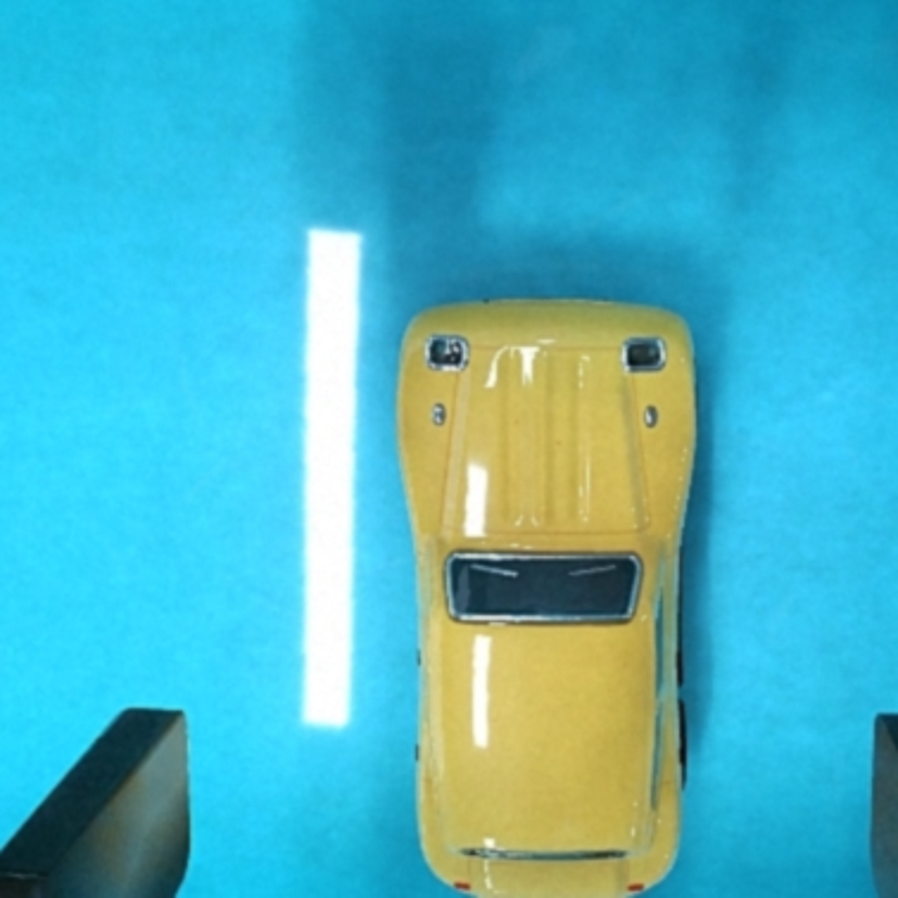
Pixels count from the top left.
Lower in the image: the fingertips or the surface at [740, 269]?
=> the fingertips
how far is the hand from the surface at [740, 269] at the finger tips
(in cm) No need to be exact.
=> 8
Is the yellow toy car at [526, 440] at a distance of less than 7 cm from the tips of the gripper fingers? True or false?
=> true
